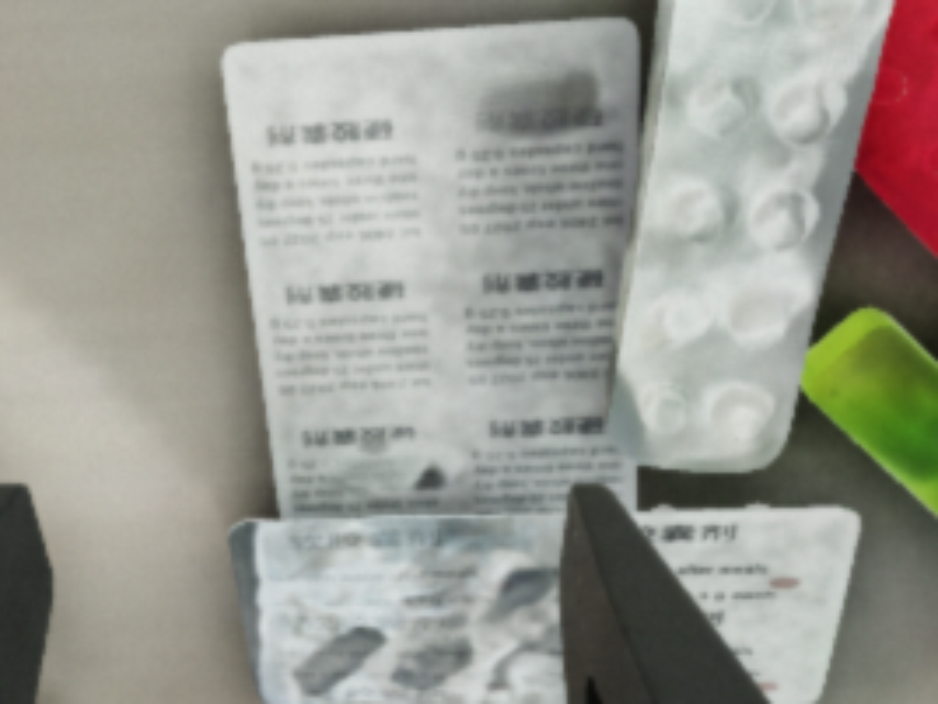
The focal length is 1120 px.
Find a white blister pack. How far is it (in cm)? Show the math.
Pixel: (722, 359)
Edge pixels: (651, 176), (842, 205)
Apparent size = sqrt((842 - 651)^2 + (205 - 176)^2) = 193 px
Actual size: about 2.8 cm
Distance = focal length * actual size / apparent size = 1120 * 2.8 / 193 = 16.2 cm
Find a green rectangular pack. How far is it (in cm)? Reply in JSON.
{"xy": [841, 373], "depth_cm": 17.6}
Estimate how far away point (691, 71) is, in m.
0.155
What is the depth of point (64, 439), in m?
0.195
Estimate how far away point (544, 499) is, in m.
0.188
